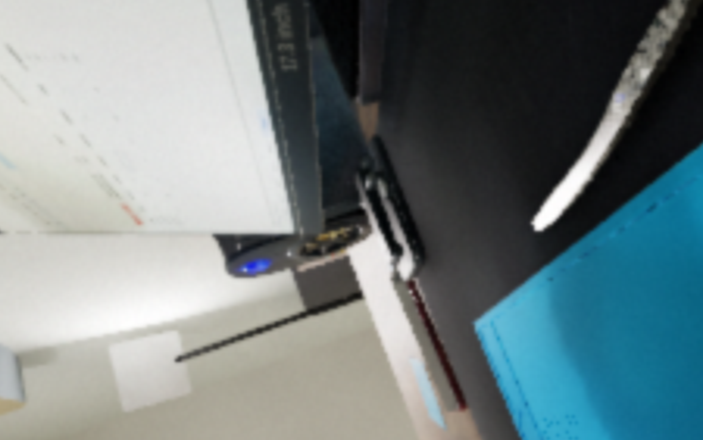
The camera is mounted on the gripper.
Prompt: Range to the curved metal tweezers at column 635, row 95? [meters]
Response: 0.146 m

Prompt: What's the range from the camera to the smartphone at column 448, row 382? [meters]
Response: 0.462 m

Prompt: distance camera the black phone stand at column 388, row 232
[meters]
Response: 0.446 m

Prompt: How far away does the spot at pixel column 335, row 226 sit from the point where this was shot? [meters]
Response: 0.534 m

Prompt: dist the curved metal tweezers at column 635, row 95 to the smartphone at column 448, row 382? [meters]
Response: 0.369 m

